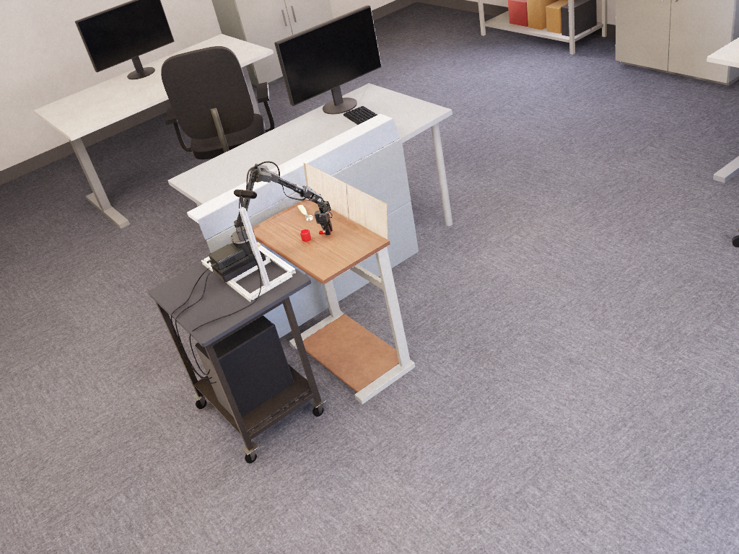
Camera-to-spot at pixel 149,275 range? 457 cm
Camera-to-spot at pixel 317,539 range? 285 cm
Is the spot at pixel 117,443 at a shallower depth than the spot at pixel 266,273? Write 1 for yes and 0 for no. 0
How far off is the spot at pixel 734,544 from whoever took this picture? 253 cm
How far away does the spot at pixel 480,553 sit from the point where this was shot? 268 cm
